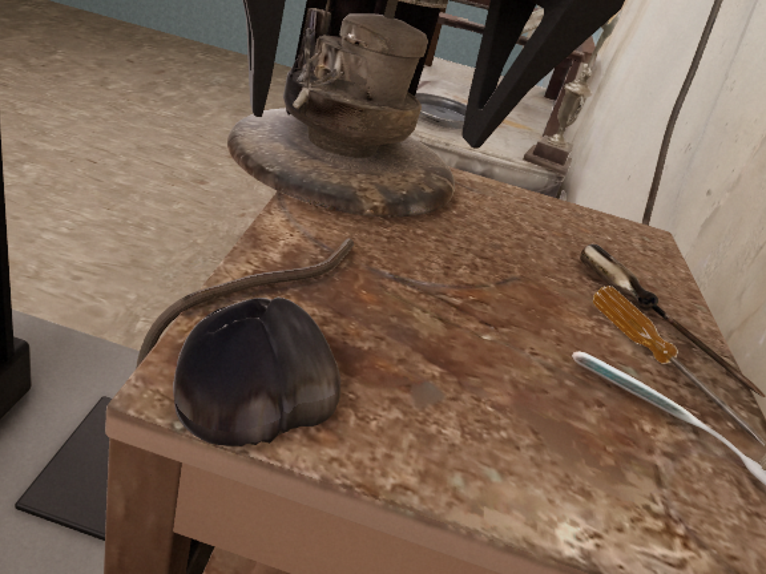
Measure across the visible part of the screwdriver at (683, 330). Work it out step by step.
Actual span ≈ 15.6 cm
Opposite edges: (583, 248), (765, 397)
Span in the image = √((765 - 583)² + (397 - 248)²) = 235 px
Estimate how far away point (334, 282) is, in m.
0.43
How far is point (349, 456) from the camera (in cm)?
30.4
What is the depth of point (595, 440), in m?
0.35
